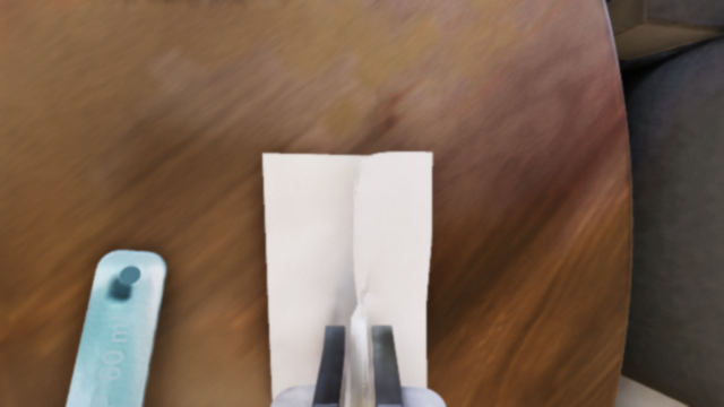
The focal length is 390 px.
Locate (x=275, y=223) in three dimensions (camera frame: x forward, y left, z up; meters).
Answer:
(0.155, 0.035, -0.008)

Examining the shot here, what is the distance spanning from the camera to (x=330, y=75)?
0.164m

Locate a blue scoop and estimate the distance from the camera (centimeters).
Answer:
(119, 381), 13.0 centimeters

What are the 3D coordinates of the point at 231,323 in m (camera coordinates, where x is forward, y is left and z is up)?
(0.157, 0.053, -0.049)

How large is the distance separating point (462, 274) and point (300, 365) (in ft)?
0.282

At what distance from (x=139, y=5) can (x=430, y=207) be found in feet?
0.426

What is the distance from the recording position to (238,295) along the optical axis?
0.157m

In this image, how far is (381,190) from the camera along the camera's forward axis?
14.1 cm

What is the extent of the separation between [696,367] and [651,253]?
0.289m

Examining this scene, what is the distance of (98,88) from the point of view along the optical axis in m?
0.139

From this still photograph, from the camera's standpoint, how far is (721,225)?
35.15 inches

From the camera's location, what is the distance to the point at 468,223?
0.619 feet

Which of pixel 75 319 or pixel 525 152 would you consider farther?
pixel 525 152

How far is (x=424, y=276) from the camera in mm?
146

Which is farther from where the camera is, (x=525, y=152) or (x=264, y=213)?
(x=525, y=152)

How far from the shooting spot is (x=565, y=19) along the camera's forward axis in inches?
7.90

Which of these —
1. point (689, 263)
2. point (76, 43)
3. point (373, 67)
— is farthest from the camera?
point (689, 263)

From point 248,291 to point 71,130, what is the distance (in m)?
0.086
